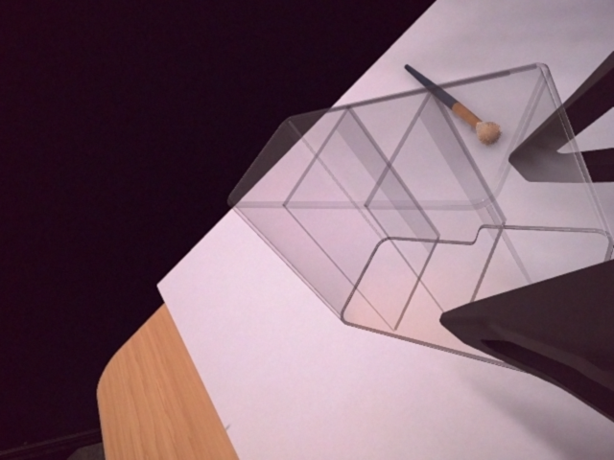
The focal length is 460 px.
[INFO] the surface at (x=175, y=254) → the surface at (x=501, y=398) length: 1.221 m
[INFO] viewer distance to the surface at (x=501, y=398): 0.182 m
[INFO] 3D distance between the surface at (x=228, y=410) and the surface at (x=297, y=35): 1.167 m
